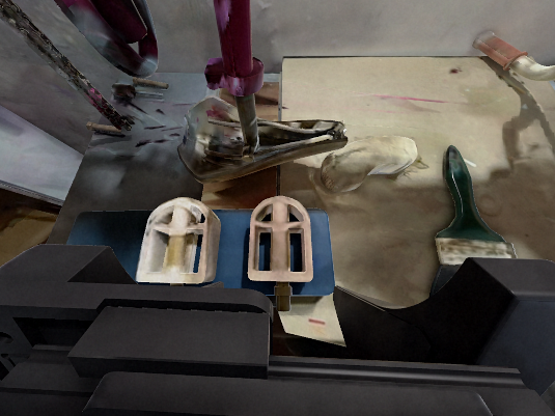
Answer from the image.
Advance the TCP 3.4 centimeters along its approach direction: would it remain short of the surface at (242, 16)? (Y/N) Y.
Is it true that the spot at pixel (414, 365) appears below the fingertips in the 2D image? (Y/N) Y.
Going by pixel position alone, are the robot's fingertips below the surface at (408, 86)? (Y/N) Y.
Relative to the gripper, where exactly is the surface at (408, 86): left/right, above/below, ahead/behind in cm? 23.5 right, 12.6 up, 33.7 forward
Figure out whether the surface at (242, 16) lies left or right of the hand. left
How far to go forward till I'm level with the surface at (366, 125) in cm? 27.5
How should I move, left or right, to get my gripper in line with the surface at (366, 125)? right
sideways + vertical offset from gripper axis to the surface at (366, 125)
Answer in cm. 14.8 right, 6.6 up
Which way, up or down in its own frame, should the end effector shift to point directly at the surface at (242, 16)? up
